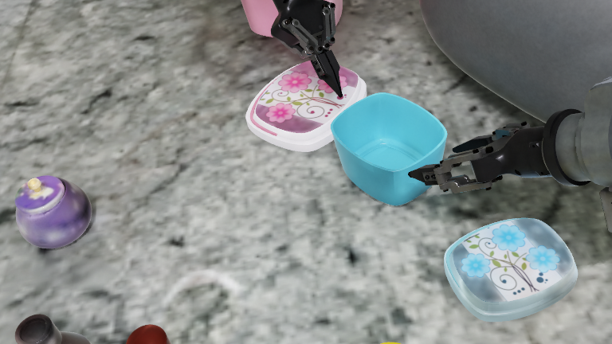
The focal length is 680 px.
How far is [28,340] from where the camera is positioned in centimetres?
61.3

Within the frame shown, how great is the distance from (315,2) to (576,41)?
32.9 cm

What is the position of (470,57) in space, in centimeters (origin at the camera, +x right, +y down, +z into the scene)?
(21.4, -14.8, 88.6)

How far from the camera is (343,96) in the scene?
0.969m

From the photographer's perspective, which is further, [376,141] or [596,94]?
[376,141]

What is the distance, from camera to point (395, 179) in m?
0.799

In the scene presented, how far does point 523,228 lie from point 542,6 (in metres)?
0.247

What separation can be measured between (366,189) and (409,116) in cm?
11.3

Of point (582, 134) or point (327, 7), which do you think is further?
point (327, 7)

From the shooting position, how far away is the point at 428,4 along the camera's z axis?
0.931 meters

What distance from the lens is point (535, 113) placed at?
0.847 metres

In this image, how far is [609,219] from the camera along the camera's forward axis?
60.4 cm

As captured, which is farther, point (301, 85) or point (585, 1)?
point (301, 85)

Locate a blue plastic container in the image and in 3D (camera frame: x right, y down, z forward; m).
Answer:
(392, 146), at (0.117, -0.035, 0.923)

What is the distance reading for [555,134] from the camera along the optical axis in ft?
1.995

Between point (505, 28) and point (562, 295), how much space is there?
0.312 m

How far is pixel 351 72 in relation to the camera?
100.5cm

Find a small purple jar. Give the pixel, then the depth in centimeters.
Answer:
(53, 224), 83.9 centimeters

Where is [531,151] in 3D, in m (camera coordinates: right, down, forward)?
(0.210, -0.019, 0.637)
